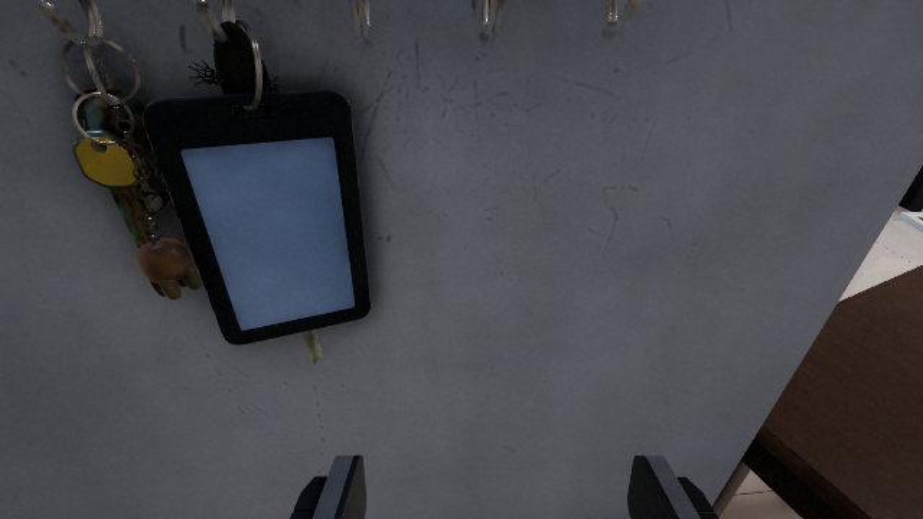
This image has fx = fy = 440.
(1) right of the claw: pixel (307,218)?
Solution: No
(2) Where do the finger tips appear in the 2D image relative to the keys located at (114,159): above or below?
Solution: Below
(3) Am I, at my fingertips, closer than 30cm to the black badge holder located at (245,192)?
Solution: Yes
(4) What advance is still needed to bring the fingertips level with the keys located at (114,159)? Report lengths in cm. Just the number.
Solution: 5.5
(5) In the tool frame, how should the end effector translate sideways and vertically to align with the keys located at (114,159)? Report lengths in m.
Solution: left: 0.132 / up: 0.084
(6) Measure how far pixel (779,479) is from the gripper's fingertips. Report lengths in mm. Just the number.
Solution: 374
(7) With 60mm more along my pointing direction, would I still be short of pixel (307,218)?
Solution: Yes
